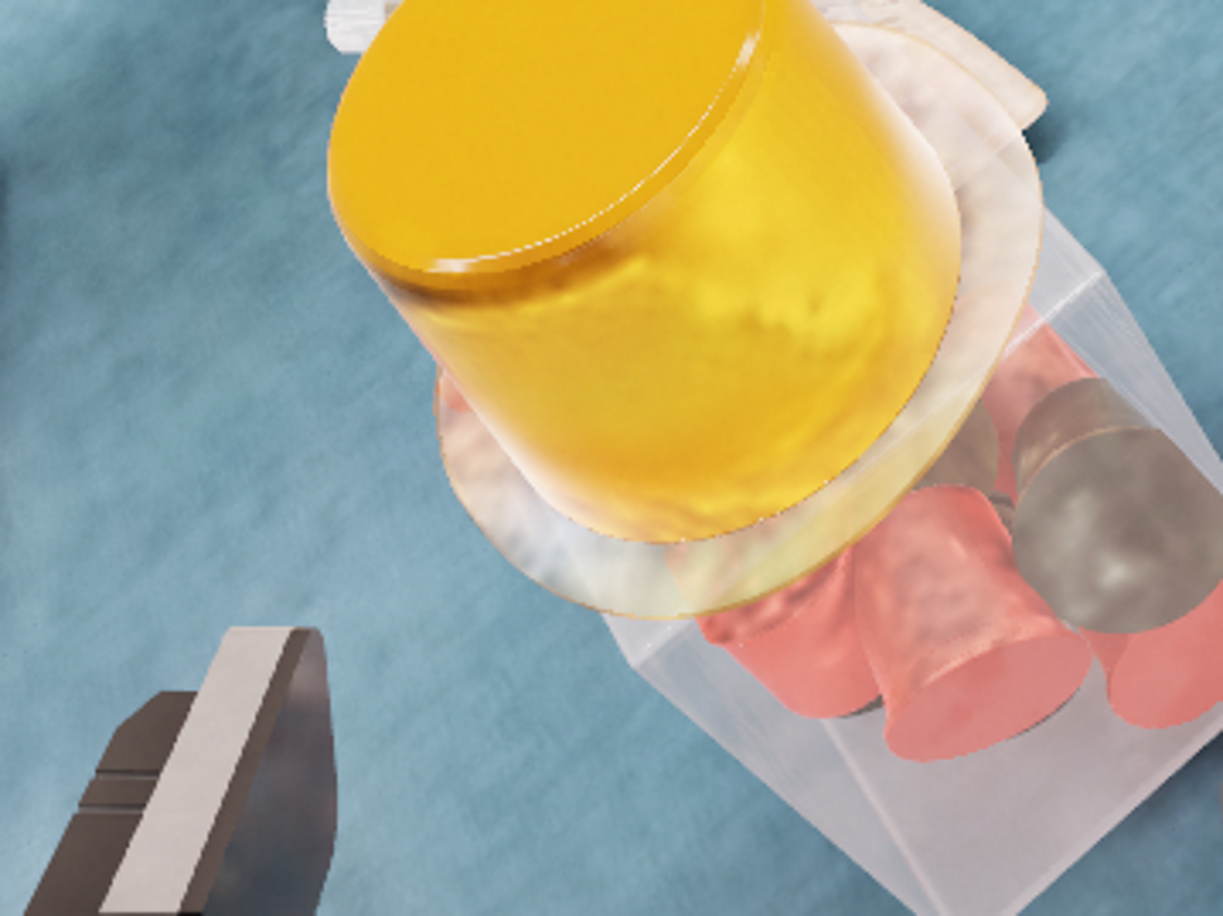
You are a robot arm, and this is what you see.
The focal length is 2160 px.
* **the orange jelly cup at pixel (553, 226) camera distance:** 25 cm
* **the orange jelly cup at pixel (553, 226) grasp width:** 9 cm
